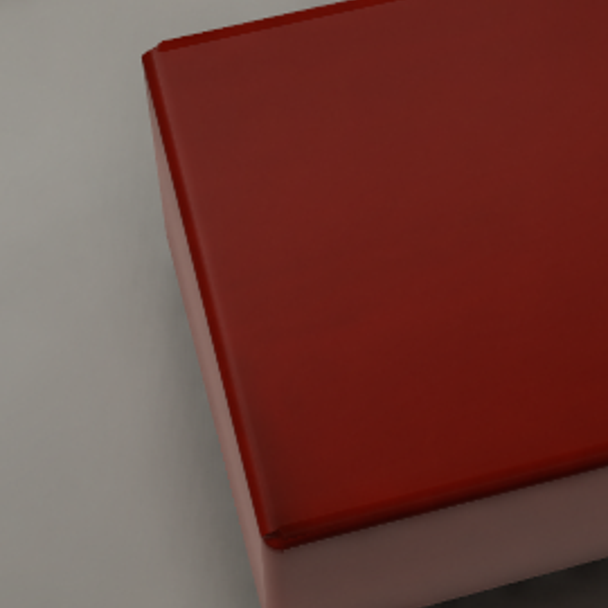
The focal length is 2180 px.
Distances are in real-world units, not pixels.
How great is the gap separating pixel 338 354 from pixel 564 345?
2.0 centimetres

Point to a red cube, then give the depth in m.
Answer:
[489,350], 0.191 m

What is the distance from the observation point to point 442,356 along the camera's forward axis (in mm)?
190

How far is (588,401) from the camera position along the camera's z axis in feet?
0.621

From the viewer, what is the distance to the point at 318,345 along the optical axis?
0.626 ft

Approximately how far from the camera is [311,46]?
200 mm

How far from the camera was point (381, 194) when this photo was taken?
0.195m

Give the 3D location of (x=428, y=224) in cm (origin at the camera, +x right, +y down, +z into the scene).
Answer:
(1.1, -0.7, 19.5)

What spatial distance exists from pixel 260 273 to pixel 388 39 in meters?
0.026

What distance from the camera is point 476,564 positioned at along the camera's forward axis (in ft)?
0.710

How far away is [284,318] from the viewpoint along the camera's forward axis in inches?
7.54

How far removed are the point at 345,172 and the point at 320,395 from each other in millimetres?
21

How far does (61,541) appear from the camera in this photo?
236mm

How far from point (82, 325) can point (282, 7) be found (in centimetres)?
4.6

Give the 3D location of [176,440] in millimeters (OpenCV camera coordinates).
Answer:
(-14, 15, 240)
